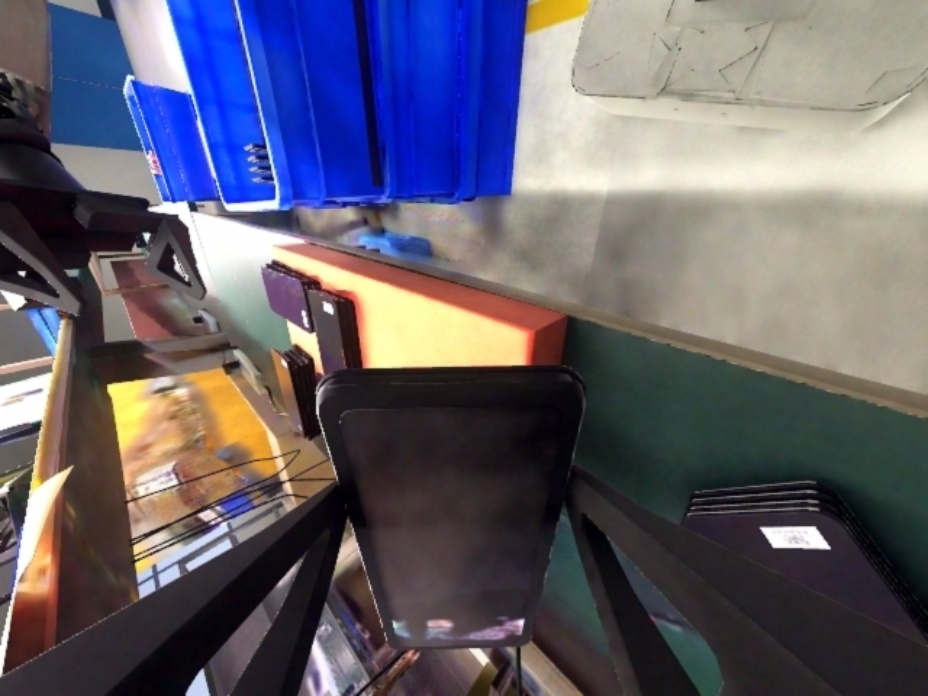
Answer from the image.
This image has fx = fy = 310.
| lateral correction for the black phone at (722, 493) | right |
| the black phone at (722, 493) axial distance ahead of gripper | 0.072m |
